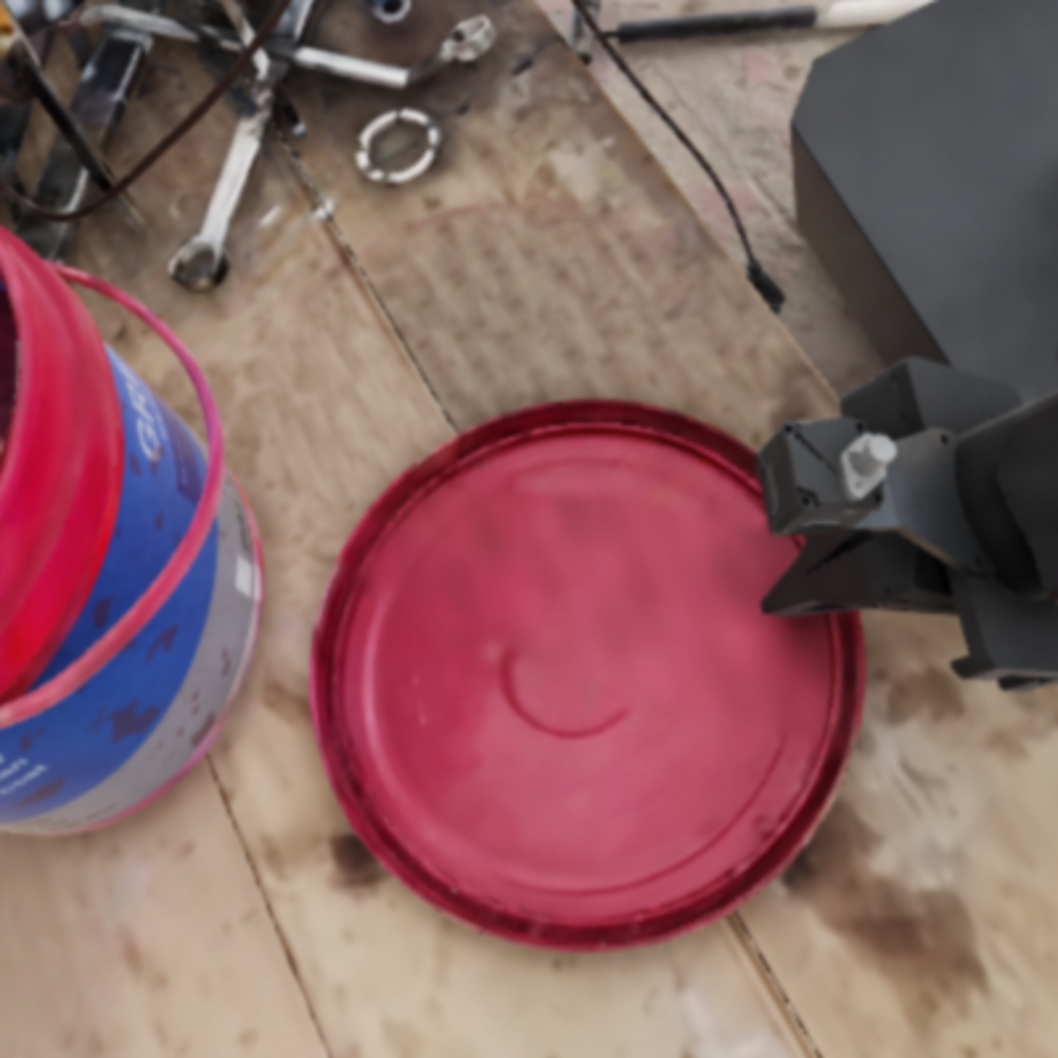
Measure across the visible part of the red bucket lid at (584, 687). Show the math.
Physical size ≈ 21.5 cm
Edge pixels: (428, 452), (732, 909)
Size in pixels = √((732 − 428)² + (909 − 452)²) = 549 px
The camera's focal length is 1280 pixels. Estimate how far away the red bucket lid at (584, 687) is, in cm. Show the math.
Distance = focal length × physical size ÷ size in pixels = 1280 × 21.5 ÷ 549 = 50.1 cm
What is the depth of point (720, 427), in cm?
52.0
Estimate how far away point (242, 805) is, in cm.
50.0
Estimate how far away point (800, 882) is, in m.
0.447
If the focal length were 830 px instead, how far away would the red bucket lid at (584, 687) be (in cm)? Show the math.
Distance = focal length × physical size ÷ size in pixels = 830 × 21.5 ÷ 549 = 32.5 cm
